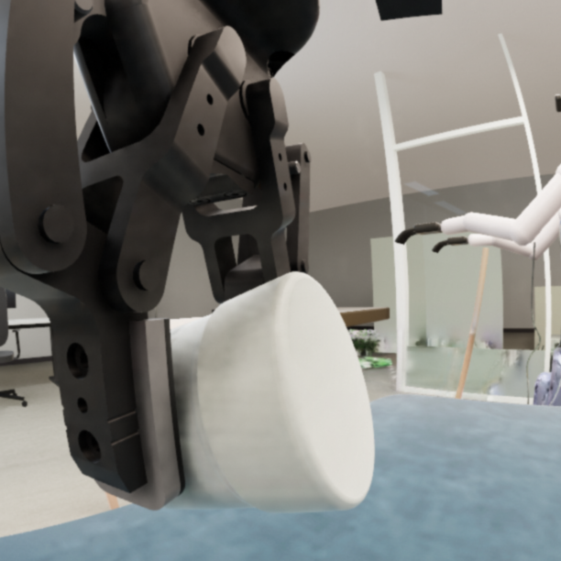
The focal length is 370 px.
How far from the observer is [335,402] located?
0.071m

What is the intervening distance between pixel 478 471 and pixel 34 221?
34.6 cm

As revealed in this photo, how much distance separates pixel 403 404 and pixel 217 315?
47.6cm

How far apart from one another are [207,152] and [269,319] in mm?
35

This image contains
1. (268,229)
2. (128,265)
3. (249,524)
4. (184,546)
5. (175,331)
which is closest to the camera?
(128,265)

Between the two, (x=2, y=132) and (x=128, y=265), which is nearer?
(x=2, y=132)

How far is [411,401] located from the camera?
493 millimetres

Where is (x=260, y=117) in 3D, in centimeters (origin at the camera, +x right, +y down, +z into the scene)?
(-0.5, -4.6, 9.7)

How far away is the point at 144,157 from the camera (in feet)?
0.198

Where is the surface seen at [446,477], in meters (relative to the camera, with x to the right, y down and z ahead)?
(0.142, 0.165, 0.262)

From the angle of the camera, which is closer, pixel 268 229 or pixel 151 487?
pixel 151 487

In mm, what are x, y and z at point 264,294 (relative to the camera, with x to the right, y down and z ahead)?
(-3, 3, 69)

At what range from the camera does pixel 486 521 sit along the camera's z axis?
18.8 cm

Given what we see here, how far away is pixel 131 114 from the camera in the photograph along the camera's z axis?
6.8 centimetres

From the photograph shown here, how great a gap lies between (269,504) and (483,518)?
229 millimetres

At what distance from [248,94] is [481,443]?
378mm

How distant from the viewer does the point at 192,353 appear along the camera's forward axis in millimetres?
70

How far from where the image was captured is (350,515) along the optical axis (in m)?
0.224

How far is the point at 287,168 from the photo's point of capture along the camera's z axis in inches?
4.35

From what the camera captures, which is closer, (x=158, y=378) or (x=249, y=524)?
(x=158, y=378)

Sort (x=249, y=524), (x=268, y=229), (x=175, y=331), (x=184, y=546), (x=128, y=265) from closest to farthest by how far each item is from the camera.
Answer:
1. (x=128, y=265)
2. (x=175, y=331)
3. (x=268, y=229)
4. (x=184, y=546)
5. (x=249, y=524)

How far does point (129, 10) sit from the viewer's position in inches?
2.19

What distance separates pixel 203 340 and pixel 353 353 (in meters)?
0.046
